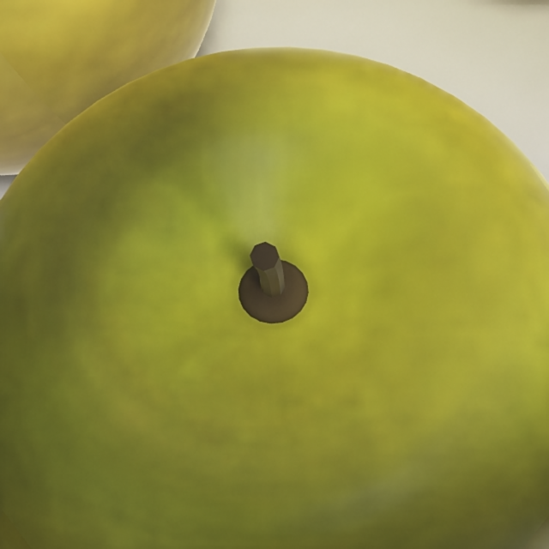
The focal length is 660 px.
Can you measure pixel column 243, row 42 to pixel column 142, row 252 (centimeters)? Answer in JSON.
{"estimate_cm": 10}

Length of the straight line joining pixel column 42, row 489 and pixel column 148, row 40 (centimeters)? Answer in JSON.
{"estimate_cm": 6}

Of the two, pixel column 243, row 42 and pixel column 212, row 9, which one is farther back? Answer in JSON.
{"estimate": "pixel column 243, row 42"}

Estimate the camera's range to pixel column 42, row 489. In centimeters, please. Answer in JSON.
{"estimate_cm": 5}

How much more depth does pixel column 540, row 157 have than pixel column 148, row 40 (centimeters)? Answer in JSON.
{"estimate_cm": 4}

